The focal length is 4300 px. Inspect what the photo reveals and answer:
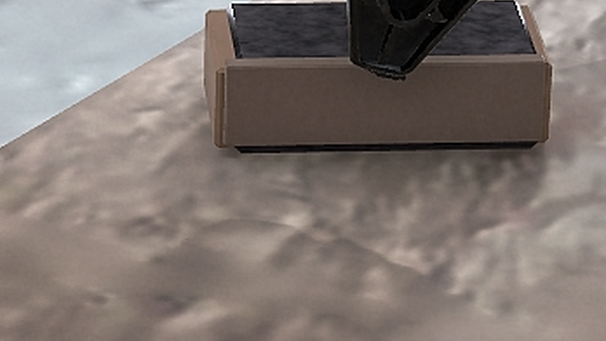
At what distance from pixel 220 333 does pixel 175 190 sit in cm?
6.9

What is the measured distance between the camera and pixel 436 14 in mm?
928

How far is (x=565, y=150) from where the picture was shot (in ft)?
3.162

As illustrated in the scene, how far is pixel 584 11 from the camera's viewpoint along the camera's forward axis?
1.038m

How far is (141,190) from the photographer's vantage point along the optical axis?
0.939 metres

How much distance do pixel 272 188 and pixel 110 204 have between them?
36 millimetres

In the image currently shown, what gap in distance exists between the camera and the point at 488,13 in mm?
978

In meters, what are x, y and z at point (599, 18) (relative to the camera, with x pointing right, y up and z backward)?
(0.071, 0.037, -1.034)

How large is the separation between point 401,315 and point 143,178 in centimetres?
8.5

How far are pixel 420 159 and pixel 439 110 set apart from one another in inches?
0.47

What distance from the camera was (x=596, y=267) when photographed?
91.0 cm

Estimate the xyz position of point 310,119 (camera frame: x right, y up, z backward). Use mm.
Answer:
(2, 11, -952)

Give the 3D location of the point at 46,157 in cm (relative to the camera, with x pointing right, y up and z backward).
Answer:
(-5.7, 0.3, -95.3)

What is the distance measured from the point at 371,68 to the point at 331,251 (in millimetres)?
45

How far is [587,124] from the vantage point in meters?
0.977

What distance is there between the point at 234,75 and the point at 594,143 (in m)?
0.085

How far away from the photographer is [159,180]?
3.097ft

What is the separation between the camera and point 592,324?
0.885 metres
